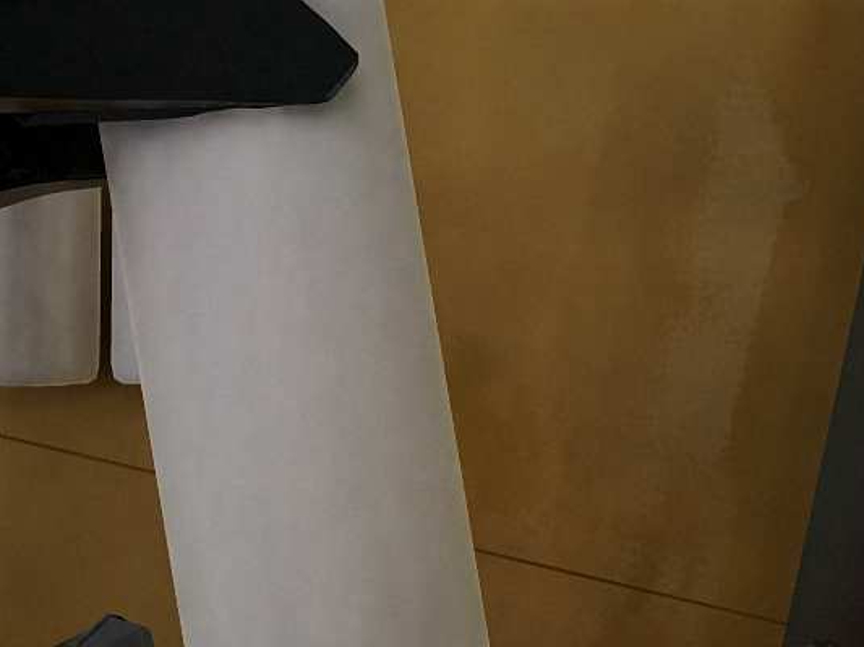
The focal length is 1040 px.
Would you say the spot at pixel [407, 587] is left or right of the gripper? left
To get my fingers lined up with the spot at pixel [219, 75], which way and how far do I move sideways? (Unit: millimeters) Just the number. Use signs: + is left. +46
Find the depth of the spot at pixel [219, 75]. (Unit: millimeters) Just the number. 185
